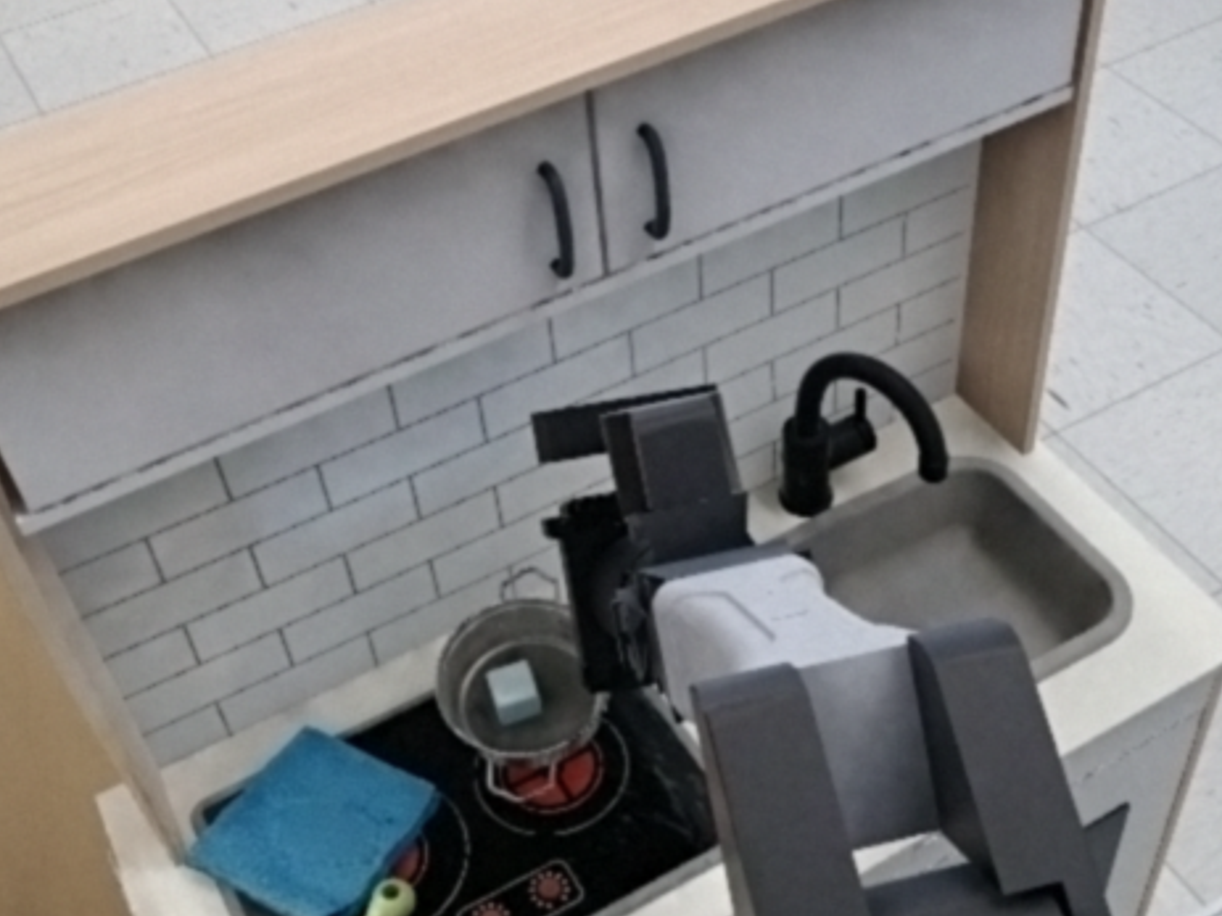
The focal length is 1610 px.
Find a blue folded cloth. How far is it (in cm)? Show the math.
Location: (320, 785)
Edge pixels: (258, 902), (369, 755)
Size in the image = √((369 - 258)² + (902 - 755)²) = 184 px
Physical size ≈ 10.7 cm
Depth = focal length × physical size / size in the image = 1610 × 10.7 / 184 = 93.6 cm
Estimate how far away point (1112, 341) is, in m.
2.170
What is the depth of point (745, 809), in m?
0.419
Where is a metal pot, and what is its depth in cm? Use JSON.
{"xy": [529, 634], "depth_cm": 94.1}
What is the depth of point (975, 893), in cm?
42.2
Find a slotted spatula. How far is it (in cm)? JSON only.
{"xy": [391, 914], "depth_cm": 87.2}
